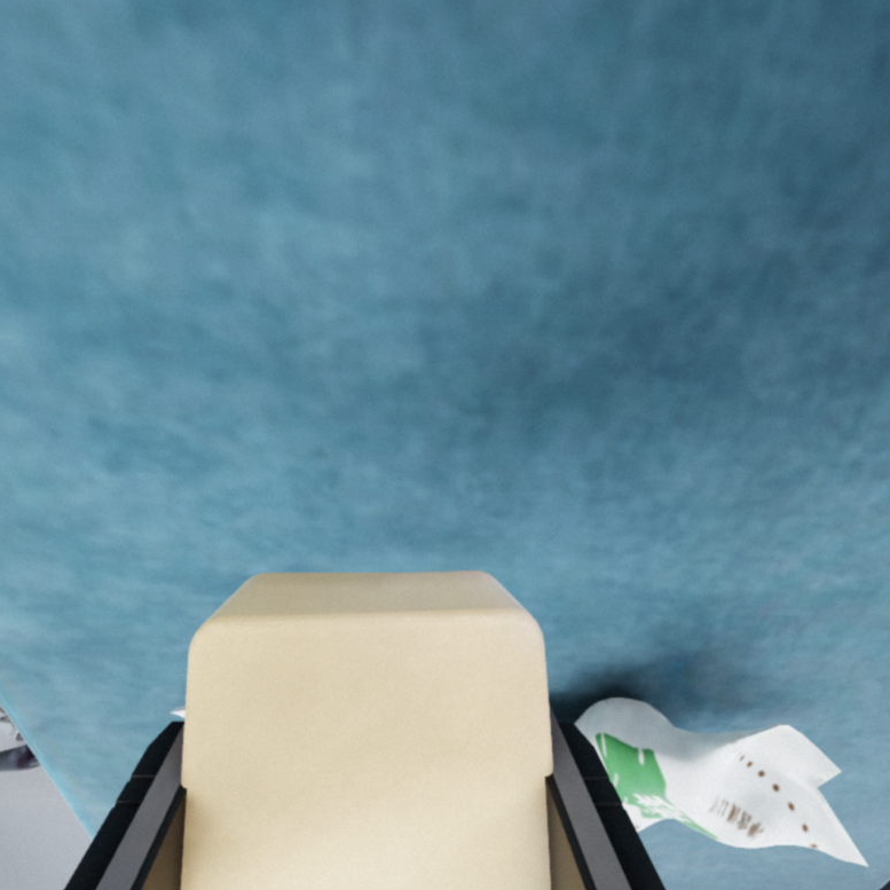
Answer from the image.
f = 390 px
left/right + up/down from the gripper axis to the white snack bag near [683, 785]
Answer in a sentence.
It's 0.135 m right and 0.114 m down.
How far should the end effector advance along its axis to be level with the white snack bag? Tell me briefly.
Around 0.067 m to go.
